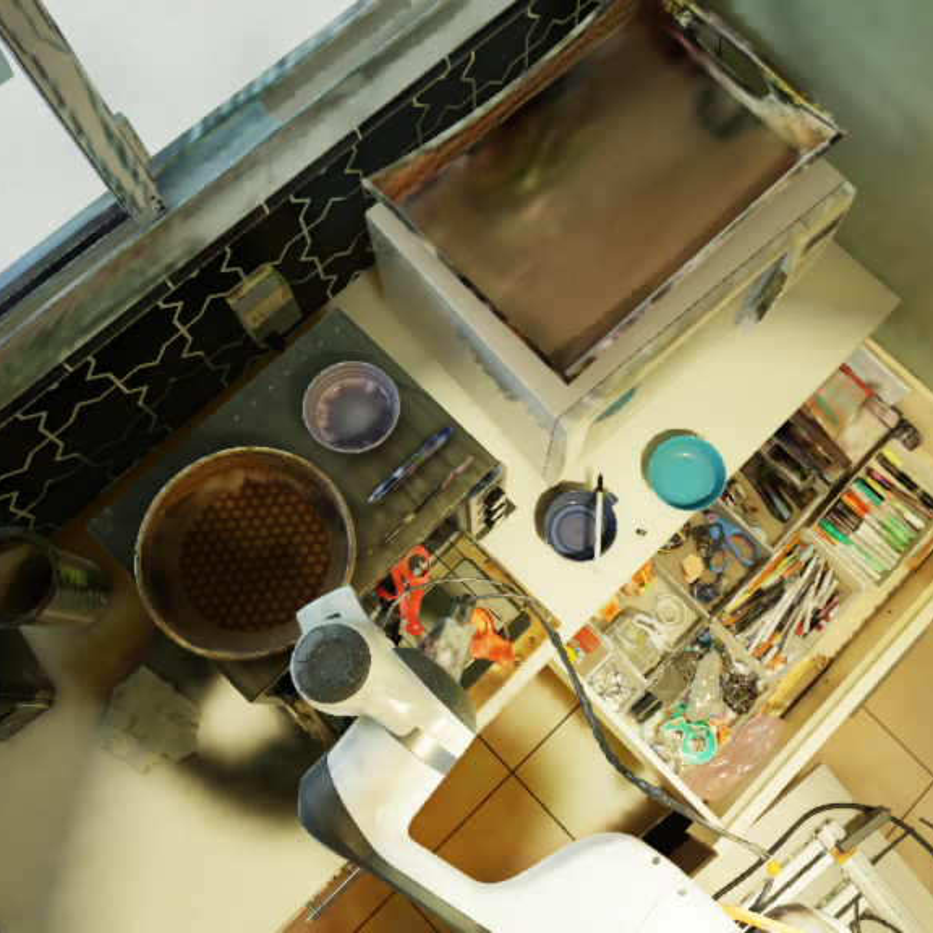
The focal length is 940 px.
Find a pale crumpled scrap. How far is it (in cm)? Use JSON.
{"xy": [140, 707], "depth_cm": 131.7}
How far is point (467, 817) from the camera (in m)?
2.175
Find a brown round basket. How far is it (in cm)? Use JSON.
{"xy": [195, 543], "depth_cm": 112.4}
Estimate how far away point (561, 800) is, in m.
2.191
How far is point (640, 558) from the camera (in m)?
1.406
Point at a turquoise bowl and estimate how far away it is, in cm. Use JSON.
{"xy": [697, 483], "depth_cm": 143.5}
